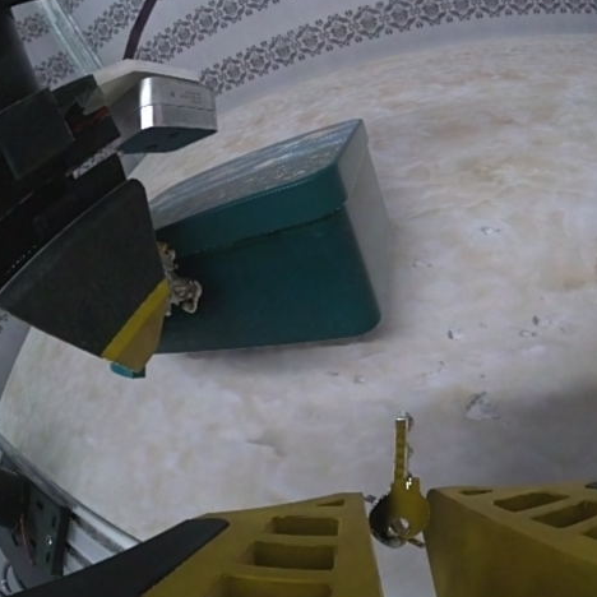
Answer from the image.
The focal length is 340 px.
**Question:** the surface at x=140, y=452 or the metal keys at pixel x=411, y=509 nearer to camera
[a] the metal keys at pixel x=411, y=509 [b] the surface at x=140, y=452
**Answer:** a

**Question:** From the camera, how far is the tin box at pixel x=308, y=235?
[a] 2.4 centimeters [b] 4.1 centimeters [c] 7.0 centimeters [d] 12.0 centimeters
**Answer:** d

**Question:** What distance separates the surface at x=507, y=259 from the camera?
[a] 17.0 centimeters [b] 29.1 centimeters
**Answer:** a

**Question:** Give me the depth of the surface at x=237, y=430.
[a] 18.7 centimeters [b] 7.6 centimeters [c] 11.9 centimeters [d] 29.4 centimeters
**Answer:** a

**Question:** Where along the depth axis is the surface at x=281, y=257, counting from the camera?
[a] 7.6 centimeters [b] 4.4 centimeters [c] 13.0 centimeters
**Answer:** c

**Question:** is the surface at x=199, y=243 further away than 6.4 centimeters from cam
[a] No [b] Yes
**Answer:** b

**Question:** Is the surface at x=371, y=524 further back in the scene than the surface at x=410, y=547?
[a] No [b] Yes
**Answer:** a

